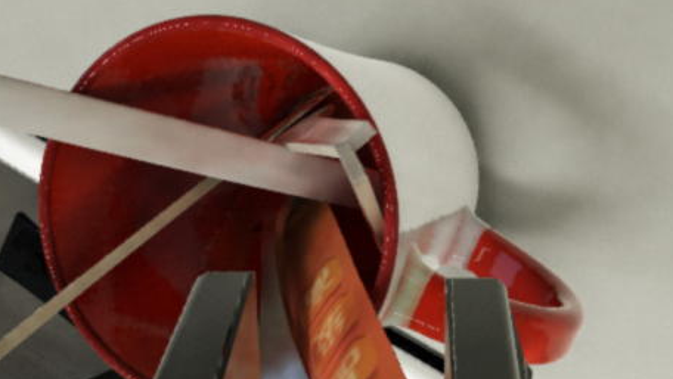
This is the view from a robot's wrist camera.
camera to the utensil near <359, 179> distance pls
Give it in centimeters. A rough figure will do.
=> 20
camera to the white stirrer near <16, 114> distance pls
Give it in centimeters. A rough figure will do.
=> 24
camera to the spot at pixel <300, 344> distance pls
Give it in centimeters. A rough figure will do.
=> 25
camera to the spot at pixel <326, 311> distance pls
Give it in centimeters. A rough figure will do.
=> 24
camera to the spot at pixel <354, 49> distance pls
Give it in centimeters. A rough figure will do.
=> 35
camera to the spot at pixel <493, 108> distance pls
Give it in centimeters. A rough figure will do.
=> 34
